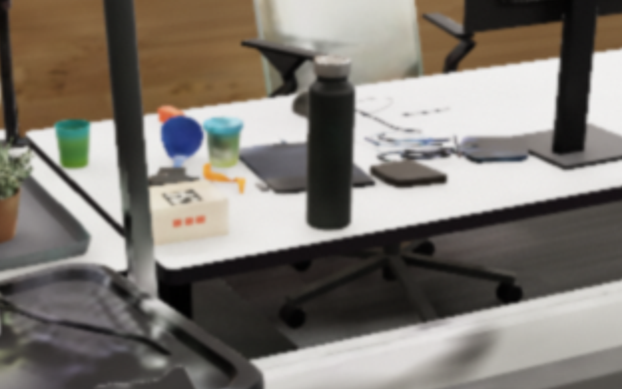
Next: the spot at x=541, y=118 or the spot at x=116, y=276, which is closer to the camera? The spot at x=116, y=276
Is the black flask at pixel x=321, y=184 nearer than 4 m to the camera or not? Yep
Report the depth value at the spot at x=262, y=316. Use meters. Around 3.47 m
